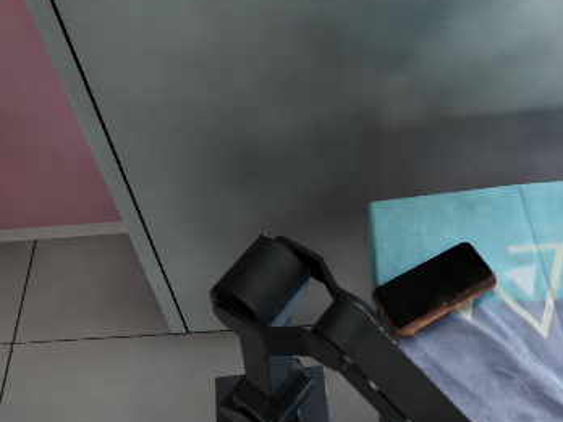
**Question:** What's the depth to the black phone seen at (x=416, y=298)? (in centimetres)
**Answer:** about 106.8 cm

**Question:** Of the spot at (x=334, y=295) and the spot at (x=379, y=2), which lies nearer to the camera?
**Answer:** the spot at (x=334, y=295)

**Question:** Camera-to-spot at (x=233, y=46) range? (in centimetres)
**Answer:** about 115.7 cm

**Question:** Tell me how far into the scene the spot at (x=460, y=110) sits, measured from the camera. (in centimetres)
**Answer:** about 128.0 cm

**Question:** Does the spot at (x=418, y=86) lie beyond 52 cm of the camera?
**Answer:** yes

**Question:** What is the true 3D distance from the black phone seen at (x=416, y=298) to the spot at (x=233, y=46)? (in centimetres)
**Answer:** about 44.2 cm

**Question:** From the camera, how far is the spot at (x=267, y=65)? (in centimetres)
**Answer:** about 119.0 cm

